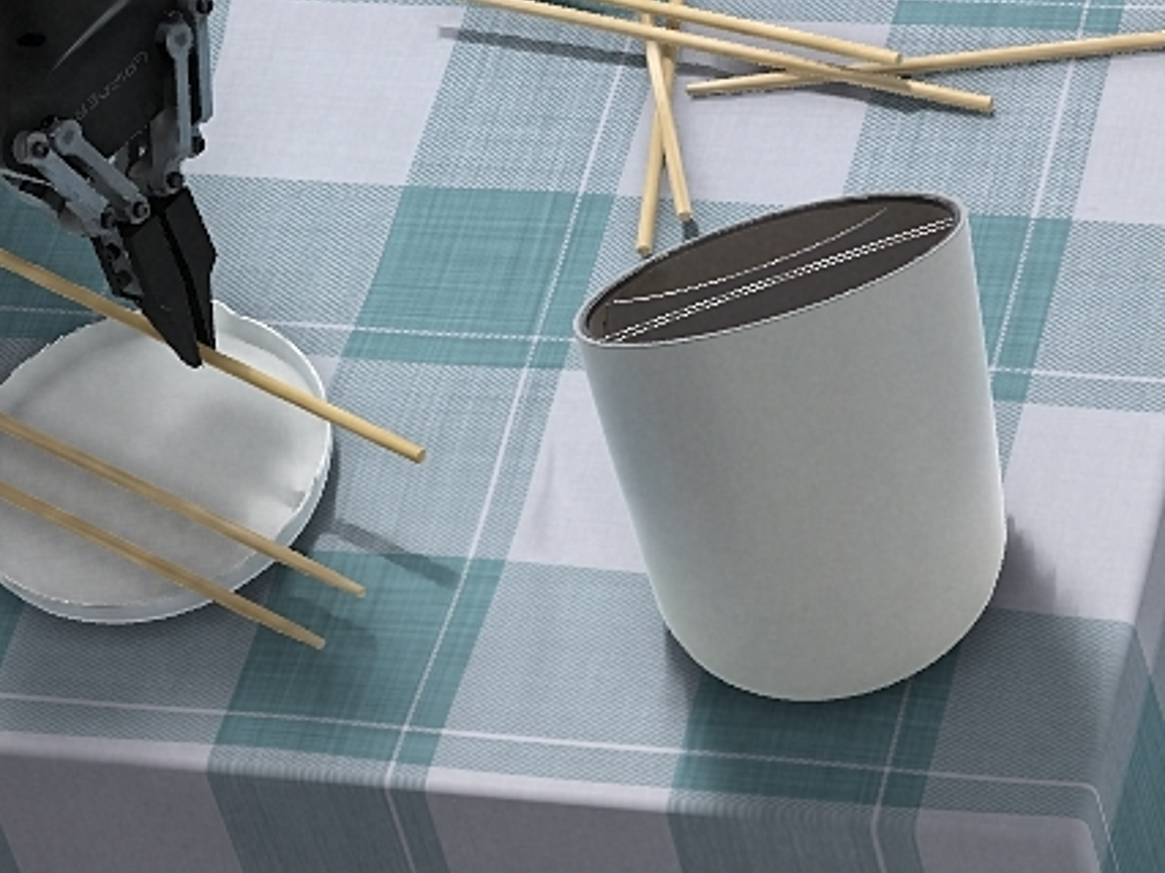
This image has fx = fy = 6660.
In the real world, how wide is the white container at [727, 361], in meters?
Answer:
It's about 0.11 metres across.
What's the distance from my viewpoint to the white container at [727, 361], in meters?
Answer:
That's 1.86 metres.
